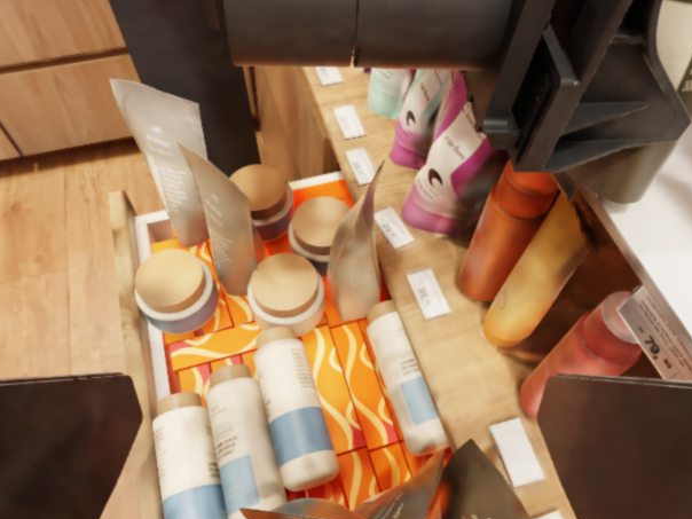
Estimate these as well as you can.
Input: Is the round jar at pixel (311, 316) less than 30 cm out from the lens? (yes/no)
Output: No
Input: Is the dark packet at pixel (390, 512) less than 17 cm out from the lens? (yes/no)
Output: No
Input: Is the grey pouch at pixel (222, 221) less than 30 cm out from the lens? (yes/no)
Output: No
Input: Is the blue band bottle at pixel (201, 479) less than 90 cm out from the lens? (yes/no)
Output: Yes
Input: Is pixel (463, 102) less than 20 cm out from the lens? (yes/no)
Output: No
